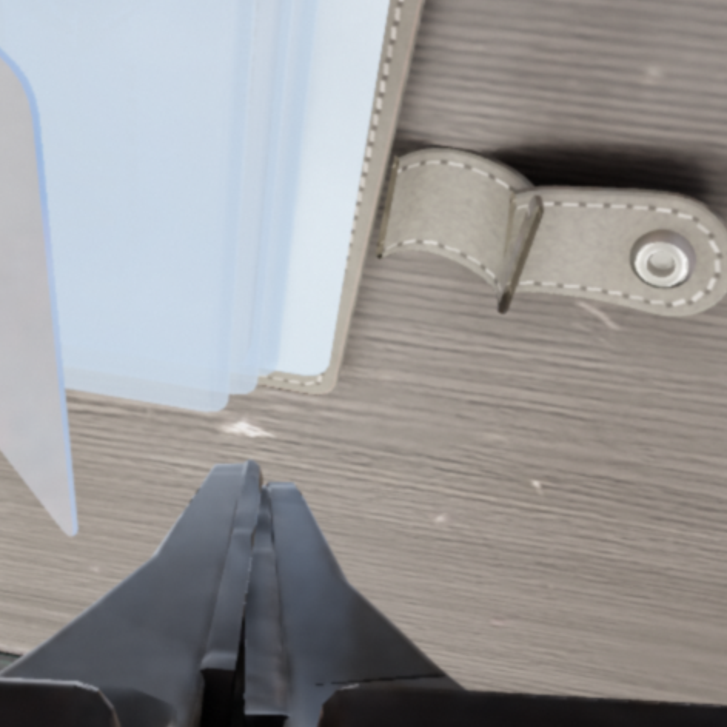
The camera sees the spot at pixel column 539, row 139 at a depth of 18.2 cm.
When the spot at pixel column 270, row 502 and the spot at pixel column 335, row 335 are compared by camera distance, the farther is the spot at pixel column 335, row 335.
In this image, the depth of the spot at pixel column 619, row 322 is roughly 21.1 cm.
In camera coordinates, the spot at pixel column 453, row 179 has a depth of 18.8 cm.
